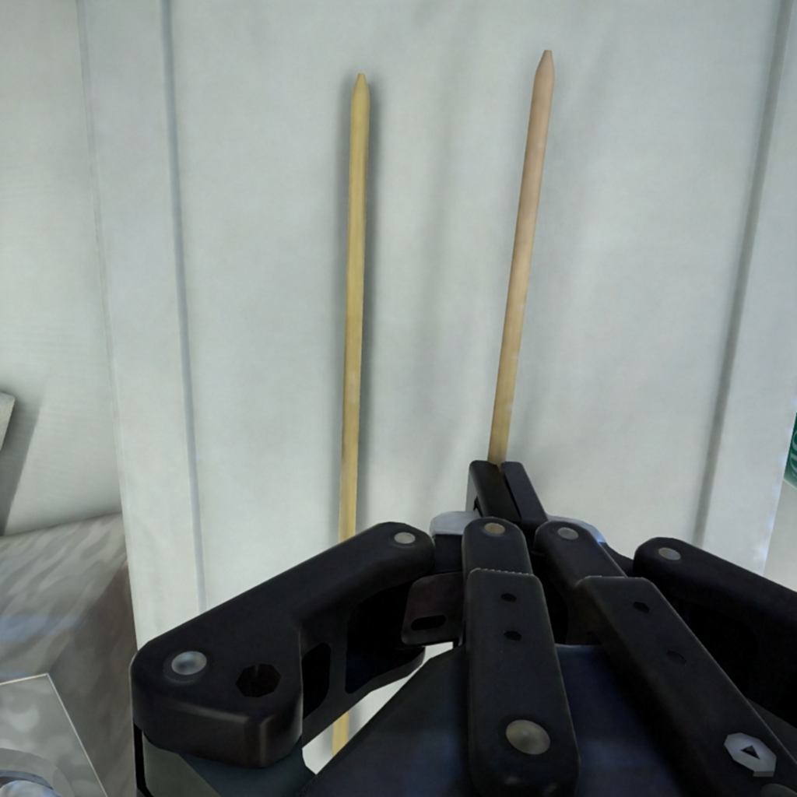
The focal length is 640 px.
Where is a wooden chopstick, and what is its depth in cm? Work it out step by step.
Pixel: (540, 79)
Edges: (494, 463), (548, 49)
Size in pixels = sqrt((548 - 494)**2 + (463 - 49)**2) = 418 px
Physical size ~ 9.7 cm
Depth = focal length * physical size / size in pixels = 640 * 9.7 / 418 = 14.9 cm
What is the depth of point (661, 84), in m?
0.165
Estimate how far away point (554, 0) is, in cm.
16.0
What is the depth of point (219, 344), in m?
0.185
